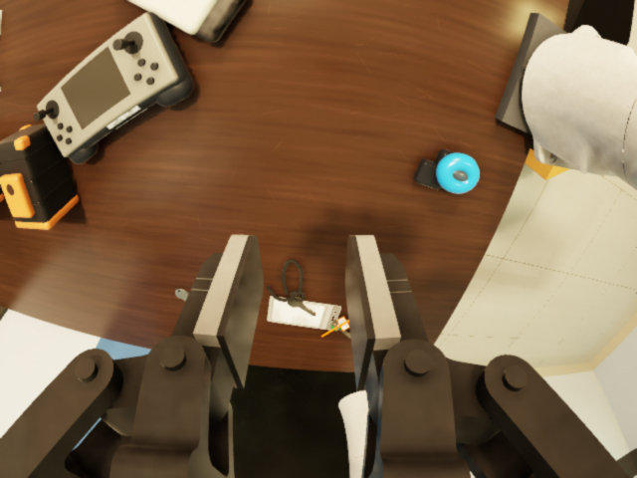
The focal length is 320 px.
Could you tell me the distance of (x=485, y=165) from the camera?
35.2 cm

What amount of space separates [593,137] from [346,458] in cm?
173.8

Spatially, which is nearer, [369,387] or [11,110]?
[369,387]

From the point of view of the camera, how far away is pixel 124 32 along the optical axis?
0.222 m

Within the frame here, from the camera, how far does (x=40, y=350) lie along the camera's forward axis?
521mm

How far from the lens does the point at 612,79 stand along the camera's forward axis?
0.158 metres

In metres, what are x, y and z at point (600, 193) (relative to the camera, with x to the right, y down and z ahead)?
(1.461, -0.234, 1.169)

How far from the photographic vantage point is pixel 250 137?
0.334 metres

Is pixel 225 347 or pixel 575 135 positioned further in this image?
pixel 575 135

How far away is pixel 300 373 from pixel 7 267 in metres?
1.633

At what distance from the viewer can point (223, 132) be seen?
1.081ft

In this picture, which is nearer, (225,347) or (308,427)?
(225,347)

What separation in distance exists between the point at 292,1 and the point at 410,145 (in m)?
0.203

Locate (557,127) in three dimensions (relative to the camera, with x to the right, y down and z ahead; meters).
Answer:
(0.242, -0.112, 0.243)

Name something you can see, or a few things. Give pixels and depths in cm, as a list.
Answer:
- blue ring [461, 172]: 32.4 cm

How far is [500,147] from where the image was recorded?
0.337 meters

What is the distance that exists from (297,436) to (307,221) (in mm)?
1505

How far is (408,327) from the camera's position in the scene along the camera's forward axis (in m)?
0.064
